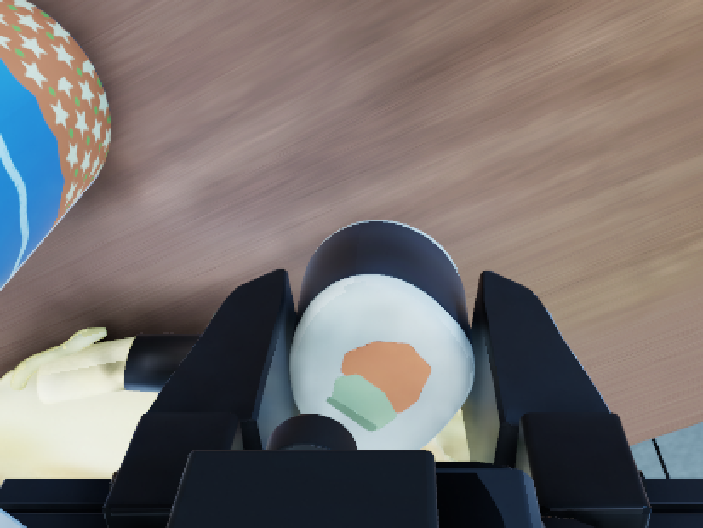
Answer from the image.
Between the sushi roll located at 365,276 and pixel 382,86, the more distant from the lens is pixel 382,86.
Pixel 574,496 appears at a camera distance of 8.5 cm.
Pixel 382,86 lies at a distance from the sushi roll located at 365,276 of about 8.5 cm.
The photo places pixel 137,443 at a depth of 9.5 cm.
